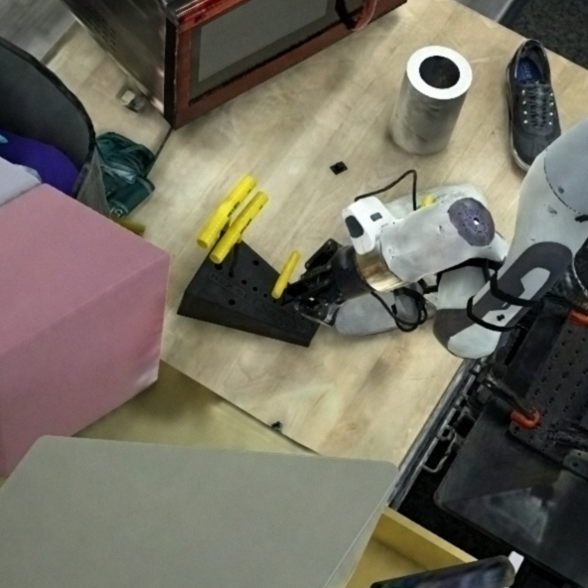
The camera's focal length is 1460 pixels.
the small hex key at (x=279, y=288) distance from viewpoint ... 2.04 m
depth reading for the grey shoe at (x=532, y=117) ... 2.32 m
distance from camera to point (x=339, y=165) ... 2.29 m
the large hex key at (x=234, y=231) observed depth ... 2.00 m
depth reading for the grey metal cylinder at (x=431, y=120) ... 2.24 m
